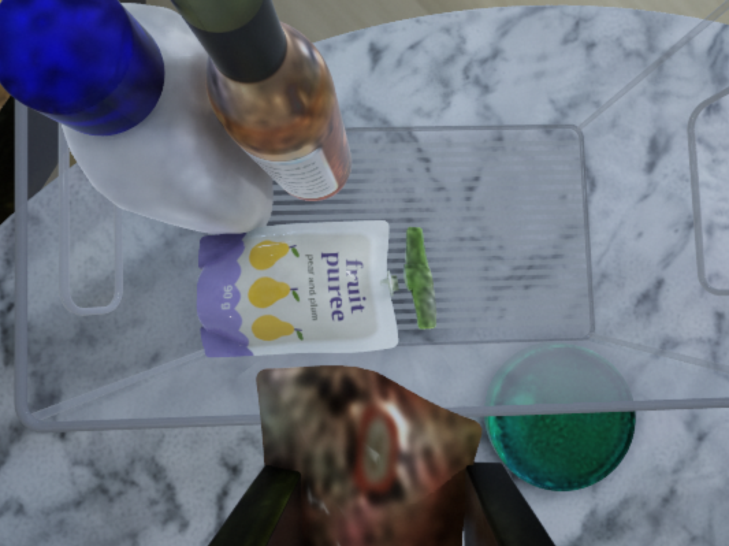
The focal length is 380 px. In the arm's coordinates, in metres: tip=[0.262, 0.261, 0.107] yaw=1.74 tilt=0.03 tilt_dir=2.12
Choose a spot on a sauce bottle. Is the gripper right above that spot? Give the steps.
Sauce bottle: at (297, 93)
Going straight down, the gripper lands at: (381, 351)
Gap right in the picture ≈ -0.029 m
Gap up in the picture ≈ 0.107 m
Picture right, in the arm's axes = (cos(yaw), sin(yaw)) = (cos(1.74), sin(1.74)) = (-0.168, 0.986)
Picture up, in the arm's axes = (-sin(yaw), cos(yaw)) = (-0.986, -0.168)
Move = gap right * picture right + gap up * picture up = -0.029 * (-0.168, 0.986) + 0.107 * (-0.986, -0.168) = (-0.101, -0.047) m
Target = tip + move = (0.262, 0.261) + (-0.101, -0.047) = (0.161, 0.214) m
Distance to move = sqrt((-0.101)^2 + (-0.047)^2) = 0.111 m
Lined up (within 0.02 m)? 0.111 >= 0.02, so no
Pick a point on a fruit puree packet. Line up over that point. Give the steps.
Fruit puree packet: at (266, 274)
Going straight down, the gripper lands at: (381, 351)
Gap right in the picture ≈ -0.064 m
Gap up in the picture ≈ 0.048 m
Picture right, in the arm's axes = (cos(yaw), sin(yaw)) = (cos(1.74), sin(1.74)) = (-0.168, 0.986)
Picture up, in the arm's axes = (-sin(yaw), cos(yaw)) = (-0.986, -0.168)
Move = gap right * picture right + gap up * picture up = -0.064 * (-0.168, 0.986) + 0.048 * (-0.986, -0.168) = (-0.037, -0.071) m
Target = tip + move = (0.262, 0.261) + (-0.037, -0.071) = (0.225, 0.190) m
Distance to move = sqrt((-0.037)^2 + (-0.071)^2) = 0.080 m
Lined up before moving (within 0.02 m)? 0.080 >= 0.02, so no
